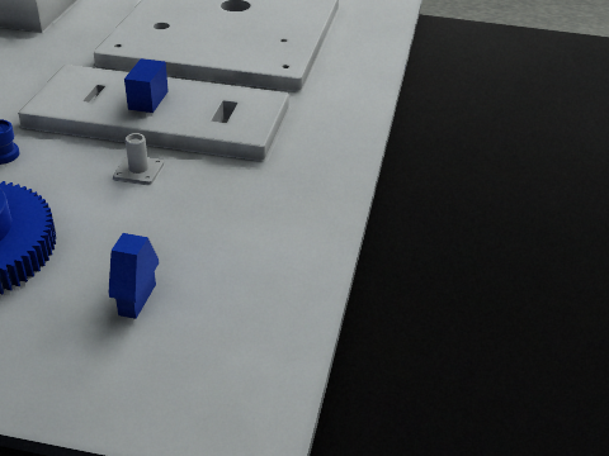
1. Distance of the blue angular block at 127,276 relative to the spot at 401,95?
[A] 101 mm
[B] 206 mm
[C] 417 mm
B
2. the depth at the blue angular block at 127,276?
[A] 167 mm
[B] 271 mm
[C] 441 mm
B
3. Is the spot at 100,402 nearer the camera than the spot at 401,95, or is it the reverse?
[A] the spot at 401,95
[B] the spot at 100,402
B
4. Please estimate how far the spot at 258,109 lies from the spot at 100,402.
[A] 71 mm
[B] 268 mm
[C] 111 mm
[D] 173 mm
D
